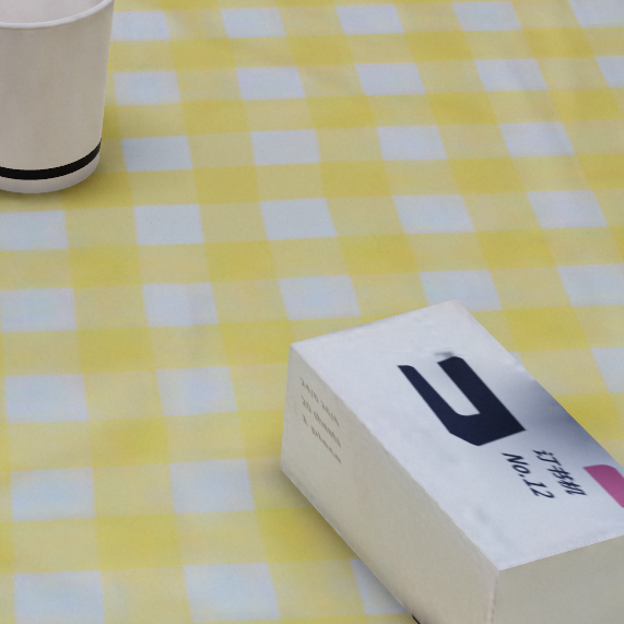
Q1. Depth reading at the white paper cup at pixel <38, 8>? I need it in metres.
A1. 0.964 metres

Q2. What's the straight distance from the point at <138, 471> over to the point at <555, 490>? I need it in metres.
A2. 0.160 metres

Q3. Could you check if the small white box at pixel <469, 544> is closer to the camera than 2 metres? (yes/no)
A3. Yes

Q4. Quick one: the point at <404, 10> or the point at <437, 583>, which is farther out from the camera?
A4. The point at <404, 10>

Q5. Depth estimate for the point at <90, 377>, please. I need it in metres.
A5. 0.848 metres

